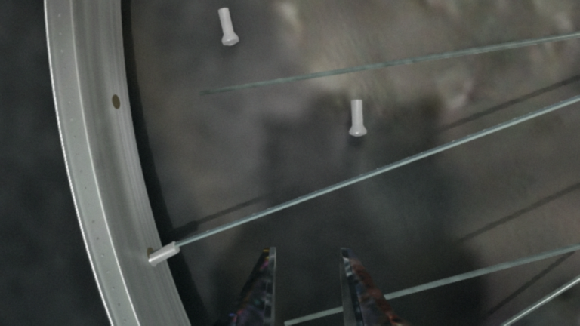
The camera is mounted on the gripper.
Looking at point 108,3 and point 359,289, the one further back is point 108,3.
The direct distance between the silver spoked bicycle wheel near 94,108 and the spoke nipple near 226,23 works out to 52 mm.
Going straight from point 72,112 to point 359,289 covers 101 mm.
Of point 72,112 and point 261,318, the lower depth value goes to point 261,318.
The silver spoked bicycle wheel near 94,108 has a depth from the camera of 158 mm.
